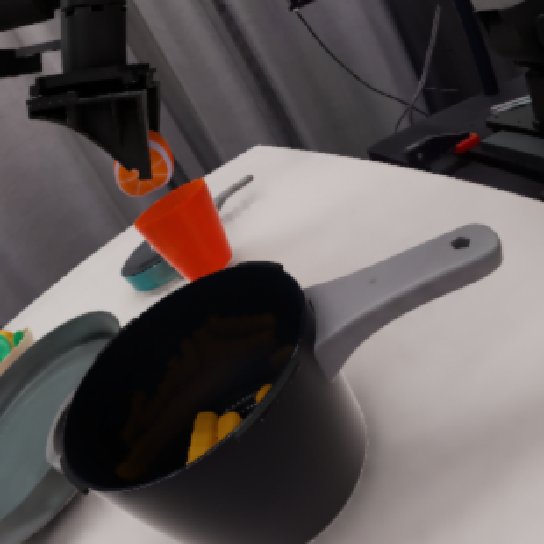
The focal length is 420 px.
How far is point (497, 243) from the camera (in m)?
0.13
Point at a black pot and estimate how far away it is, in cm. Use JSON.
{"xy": [286, 329], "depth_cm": 20.3}
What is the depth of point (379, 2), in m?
1.19
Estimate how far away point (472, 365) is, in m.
0.19
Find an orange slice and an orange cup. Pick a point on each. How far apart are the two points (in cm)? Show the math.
Orange slice: at (160, 148), depth ≈ 32.9 cm
Orange cup: at (202, 232), depth ≈ 36.1 cm
Gap across the image ≈ 7.8 cm
Depth gap = 36.1 - 32.9 = 3.2 cm
Total distance = sqrt(gap across the image^2 + depth gap^2) = sqrt(7.8^2 + 3.2^2) = 8.4 cm
